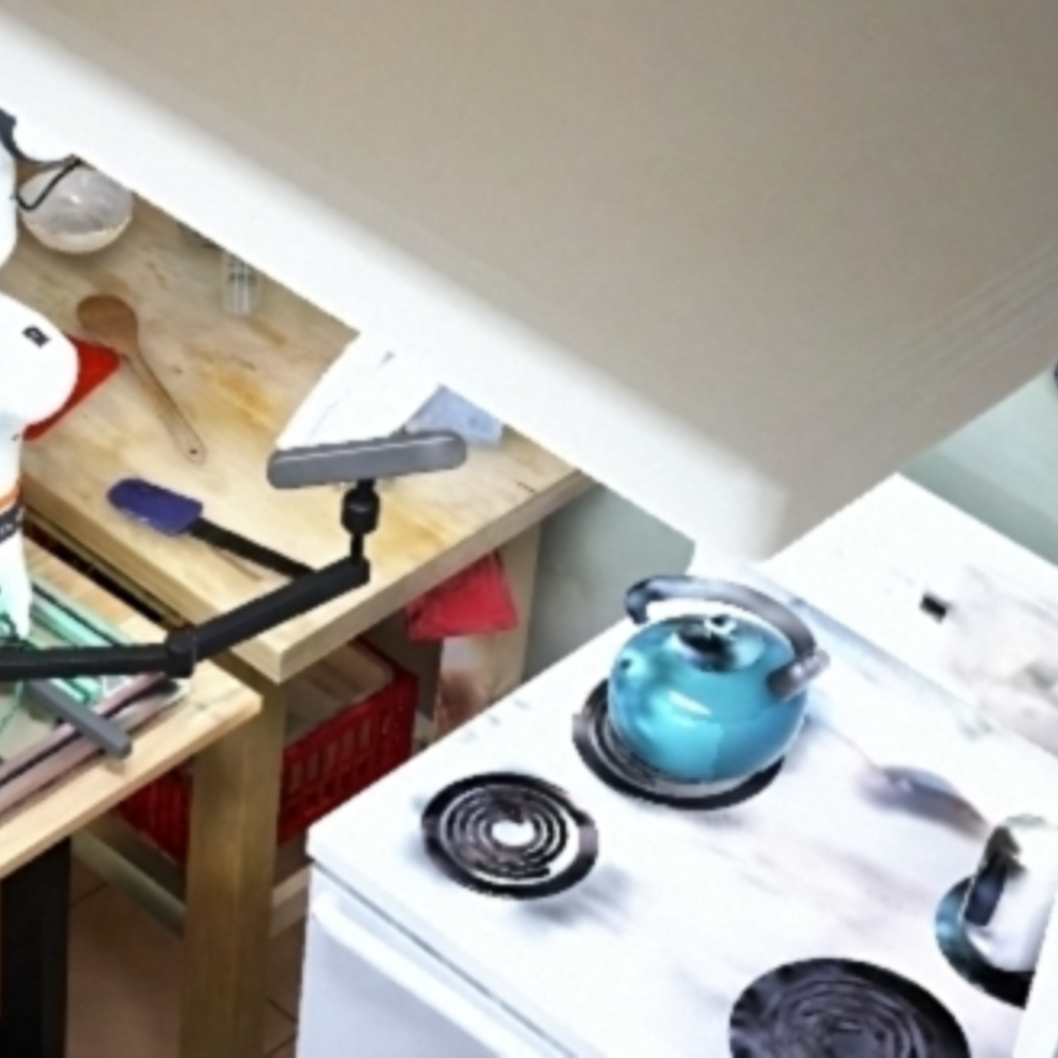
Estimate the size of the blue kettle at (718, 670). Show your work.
Actual size ≈ 20.4 cm
Edge pixels: (696, 777), (737, 582)
Size in the image = √((737 - 696)² + (777 - 582)²) = 199 px
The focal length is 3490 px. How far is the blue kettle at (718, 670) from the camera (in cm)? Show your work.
Distance from the camera = focal length · actual size / size in the image = 3490 · 20.4 / 199 = 357.8 cm
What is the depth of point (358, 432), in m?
3.804
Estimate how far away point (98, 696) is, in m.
3.603
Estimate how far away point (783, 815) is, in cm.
348.0
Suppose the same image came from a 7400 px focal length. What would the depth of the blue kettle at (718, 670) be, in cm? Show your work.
Distance from the camera = focal length · actual size / size in the image = 7400 · 20.4 / 199 = 758.6 cm
